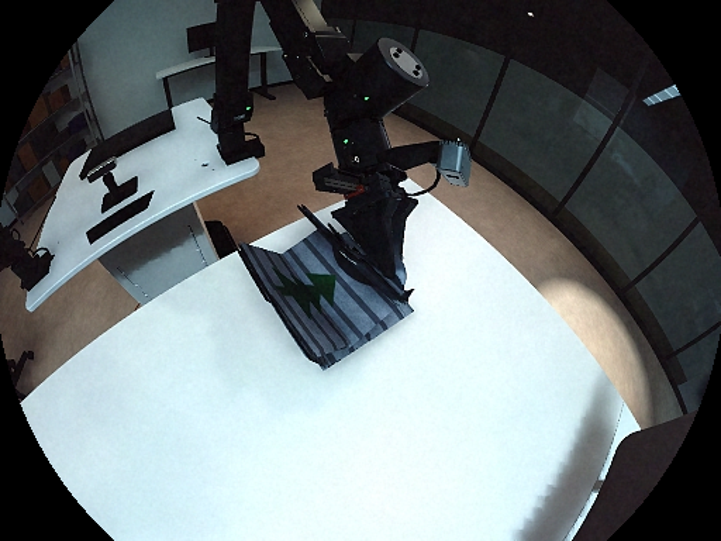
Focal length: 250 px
Of the two, the surface at column 310, row 279 and the surface at column 371, row 468, which one is farther back?
surface at column 310, row 279
Of the two, the surface at column 349, row 317 and the surface at column 228, row 203, which one is farther back?
surface at column 228, row 203
Of the two, the surface at column 187, row 241 and the surface at column 549, row 272, which one is farther back?
surface at column 549, row 272
What's the depth to the surface at column 93, row 317, in inches?
33.1
Calculate the distance from the surface at column 93, row 317 to the surface at column 187, row 241. Answer in inches.
42.8
